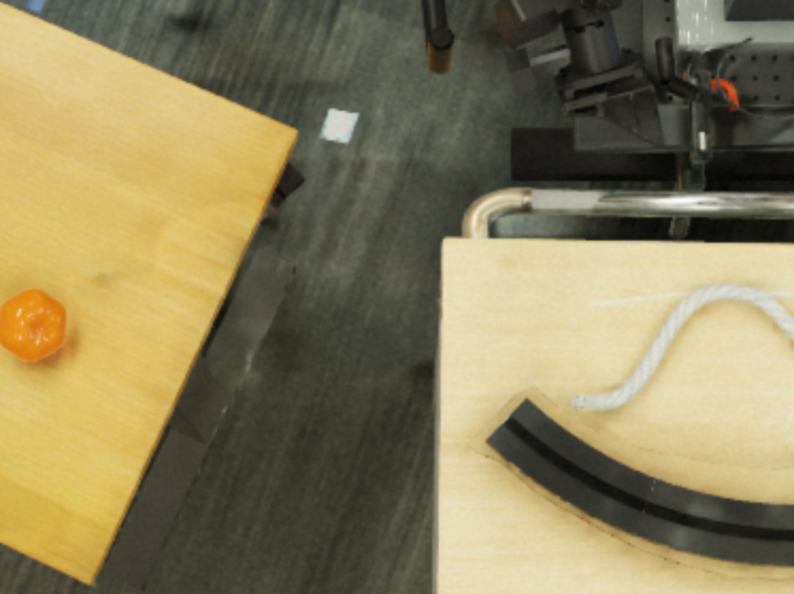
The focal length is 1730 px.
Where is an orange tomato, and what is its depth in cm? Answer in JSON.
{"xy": [28, 311], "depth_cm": 204.3}
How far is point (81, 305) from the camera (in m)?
2.12
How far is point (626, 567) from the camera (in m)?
1.84
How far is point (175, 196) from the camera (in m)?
2.15
